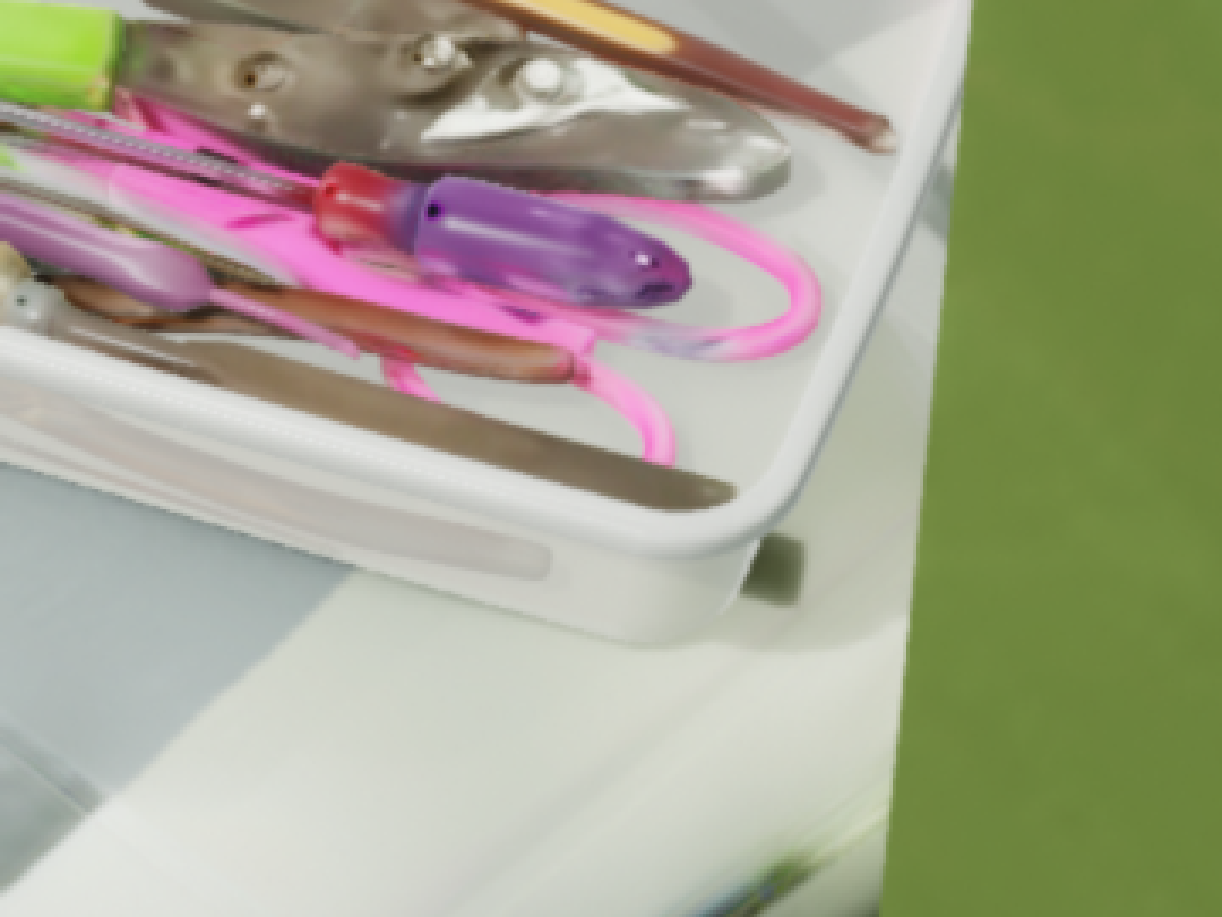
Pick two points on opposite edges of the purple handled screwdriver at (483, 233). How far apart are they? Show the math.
Actual size ≈ 11.7 cm
Edge pixels: (98, 148), (691, 280)
Apparent size = √((691 - 98)² + (280 - 148)²) = 608 px
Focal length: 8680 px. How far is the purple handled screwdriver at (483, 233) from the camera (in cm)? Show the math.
Depth = focal length × actual size / apparent size = 8680 × 11.7 / 608 = 167.0 cm
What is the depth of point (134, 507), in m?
1.627
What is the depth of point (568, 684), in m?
1.611
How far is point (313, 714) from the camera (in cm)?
160.2
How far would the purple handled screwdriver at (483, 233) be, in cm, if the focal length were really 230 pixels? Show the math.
Depth = focal length × actual size / apparent size = 230 × 11.7 / 608 = 4.4 cm
